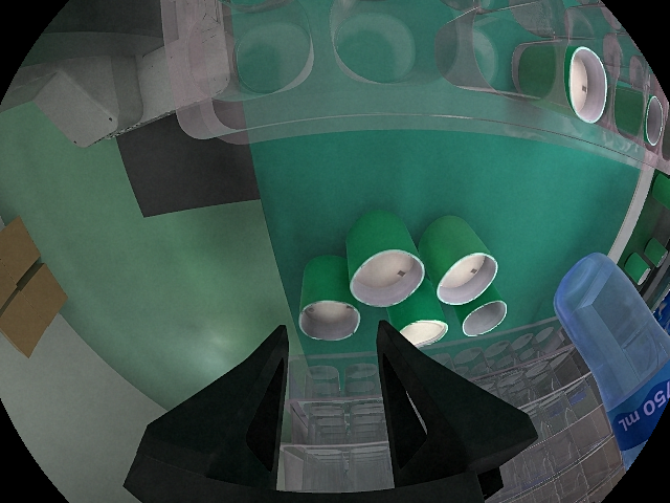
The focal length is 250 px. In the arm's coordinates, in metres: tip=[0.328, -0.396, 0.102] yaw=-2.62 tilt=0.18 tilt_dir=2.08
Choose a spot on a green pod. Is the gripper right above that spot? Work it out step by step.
Green pod: at (399, 265)
Where the gripper would land: (331, 307)
Error right in the image ≈ 0.029 m
Error up in the image ≈ 0.027 m
Image right, in the arm's axes = (cos(yaw), sin(yaw)) = (cos(-2.62), sin(-2.62)) = (-0.867, -0.498)
Image up, in the arm's axes = (-sin(yaw), cos(yaw)) = (0.498, -0.867)
Move = error right · image right + error up · image up = 0.029 · (-0.867, -0.498) + 0.027 · (0.498, -0.867) = (-0.012, -0.038) m
Target = tip + move = (0.328, -0.396) + (-0.012, -0.038) = (0.316, -0.434) m
Distance to move = √((-0.012)² + (-0.038)²) = 0.040 m
Lined up (within 0.02 m)? 0.040 ≥ 0.02, so no
